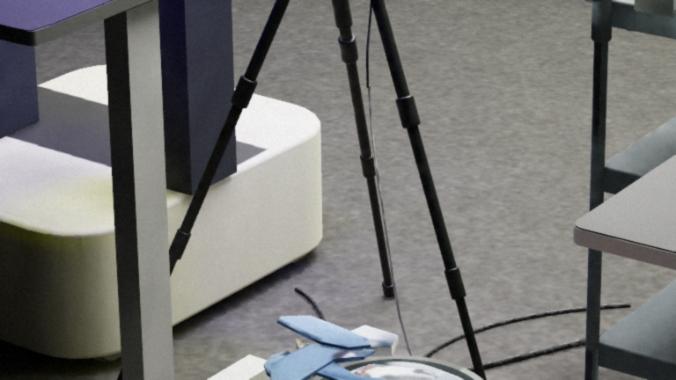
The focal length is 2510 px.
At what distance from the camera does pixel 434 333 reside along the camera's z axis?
482.1 centimetres

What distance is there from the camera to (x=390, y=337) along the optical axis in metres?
3.72

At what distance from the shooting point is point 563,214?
5348 mm

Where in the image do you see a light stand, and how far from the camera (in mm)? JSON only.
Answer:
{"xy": [453, 281], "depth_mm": 4210}

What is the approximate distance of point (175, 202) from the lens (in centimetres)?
470.3

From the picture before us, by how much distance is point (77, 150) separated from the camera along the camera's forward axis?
493.3 cm

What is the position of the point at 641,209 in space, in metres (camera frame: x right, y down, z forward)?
(0.411, 0.027, 3.405)

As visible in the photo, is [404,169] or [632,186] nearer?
[632,186]

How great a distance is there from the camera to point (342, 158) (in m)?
5.66

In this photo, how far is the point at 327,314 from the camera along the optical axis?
4.91 metres

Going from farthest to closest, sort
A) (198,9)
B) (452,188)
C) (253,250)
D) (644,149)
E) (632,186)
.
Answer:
1. (452,188)
2. (253,250)
3. (198,9)
4. (644,149)
5. (632,186)

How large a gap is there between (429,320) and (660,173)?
1408 mm

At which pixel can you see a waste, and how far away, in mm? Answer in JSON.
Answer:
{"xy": [324, 334], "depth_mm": 3695}

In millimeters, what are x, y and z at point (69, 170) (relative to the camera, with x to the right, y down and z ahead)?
(-517, -38, 4841)

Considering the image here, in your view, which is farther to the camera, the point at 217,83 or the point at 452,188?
the point at 452,188

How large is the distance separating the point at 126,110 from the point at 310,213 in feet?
3.19

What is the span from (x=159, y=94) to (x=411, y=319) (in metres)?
0.91

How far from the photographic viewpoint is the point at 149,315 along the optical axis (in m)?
4.31

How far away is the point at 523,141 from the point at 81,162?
4.147 feet
